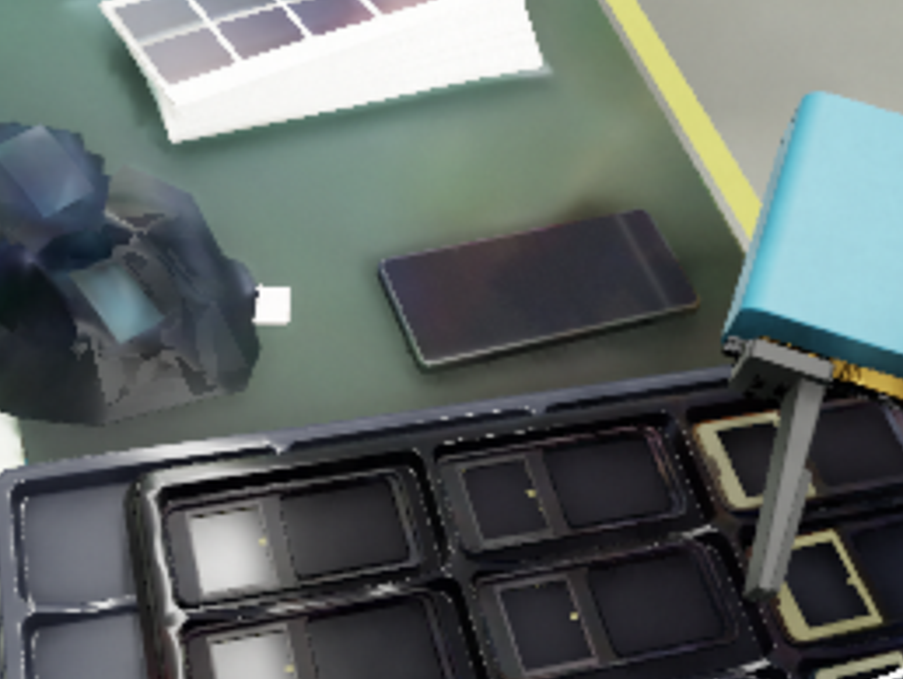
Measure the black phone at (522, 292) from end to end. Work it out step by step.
True size ≈ 15.6 cm
Edge pixels: (396, 318), (678, 262)
Apparent size = √((678 - 396)² + (318 - 262)²) = 288 px
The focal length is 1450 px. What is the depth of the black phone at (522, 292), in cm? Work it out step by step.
Distance = focal length × true size / apparent size = 1450 × 15.6 / 288 = 78.5 cm
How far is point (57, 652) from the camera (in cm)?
58.5
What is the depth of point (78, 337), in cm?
68.4
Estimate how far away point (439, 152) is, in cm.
81.3
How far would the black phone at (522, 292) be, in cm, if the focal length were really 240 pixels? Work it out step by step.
Distance = focal length × true size / apparent size = 240 × 15.6 / 288 = 13.0 cm
